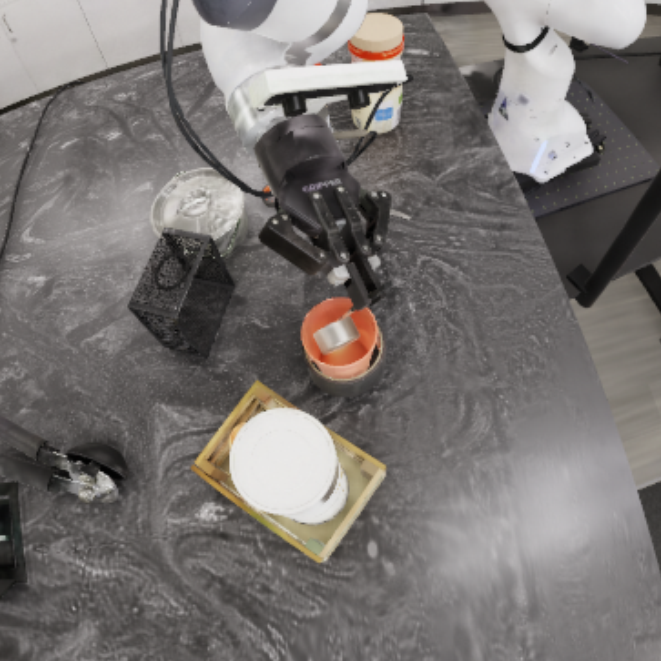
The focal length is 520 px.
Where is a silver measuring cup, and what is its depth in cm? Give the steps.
Pixel: (332, 335)
Edge pixels: (319, 347), (355, 322)
Size in the image = sqrt((355 - 319)**2 + (347 - 322)**2) = 44 px
Actual size ~ 4.3 cm
Depth = focal length * actual size / size in the image = 520 * 4.3 / 44 = 50.8 cm
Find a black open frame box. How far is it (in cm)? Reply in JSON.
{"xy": [135, 310], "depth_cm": 49.6}
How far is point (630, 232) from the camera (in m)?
0.666
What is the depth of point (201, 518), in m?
0.511
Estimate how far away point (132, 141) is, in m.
0.740
